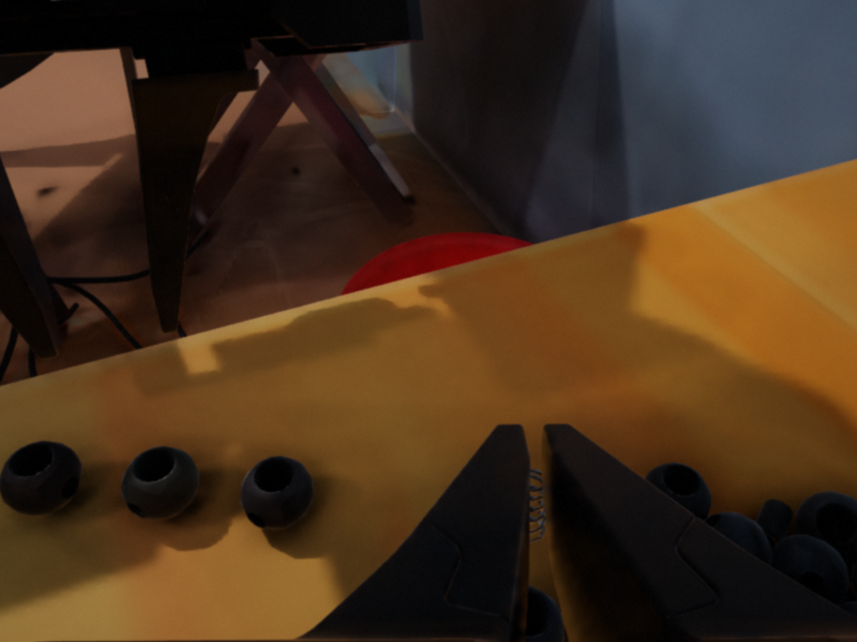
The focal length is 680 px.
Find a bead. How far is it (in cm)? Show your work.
Pixel: (146, 489)
Opposite edges: (159, 446), (159, 519)
Size in pixels = 519 - 446 = 73 px
Real size: about 1.8 cm
Distance = focal length * real size / size in pixels = 680 * 1.8 / 73 = 16.8 cm
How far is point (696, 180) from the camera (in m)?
0.72
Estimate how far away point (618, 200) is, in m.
0.84
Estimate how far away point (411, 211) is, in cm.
112.0
